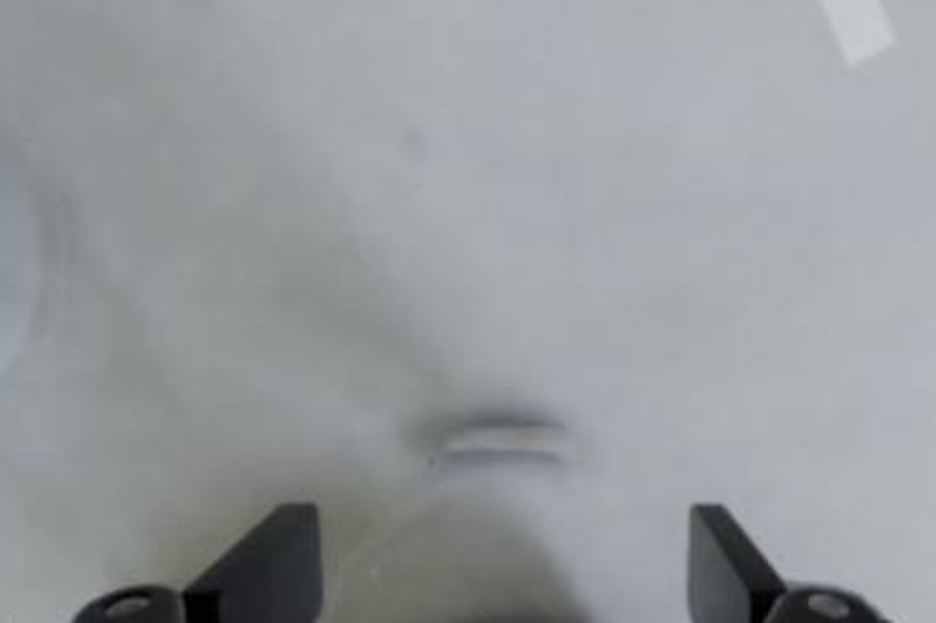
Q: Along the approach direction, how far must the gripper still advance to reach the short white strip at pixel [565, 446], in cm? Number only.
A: 5
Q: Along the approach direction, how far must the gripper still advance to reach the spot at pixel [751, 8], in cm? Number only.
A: 5
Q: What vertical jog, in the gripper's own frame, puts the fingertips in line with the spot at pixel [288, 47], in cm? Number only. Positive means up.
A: 11
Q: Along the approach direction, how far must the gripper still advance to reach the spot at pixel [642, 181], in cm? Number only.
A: 6
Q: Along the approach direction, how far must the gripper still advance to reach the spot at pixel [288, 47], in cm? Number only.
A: 5
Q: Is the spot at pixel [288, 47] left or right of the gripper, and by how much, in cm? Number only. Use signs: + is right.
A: -6
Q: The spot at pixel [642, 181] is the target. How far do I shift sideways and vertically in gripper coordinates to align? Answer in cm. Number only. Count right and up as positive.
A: [3, 8]
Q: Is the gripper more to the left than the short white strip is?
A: yes
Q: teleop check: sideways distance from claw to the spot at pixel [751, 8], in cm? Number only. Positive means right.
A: 6
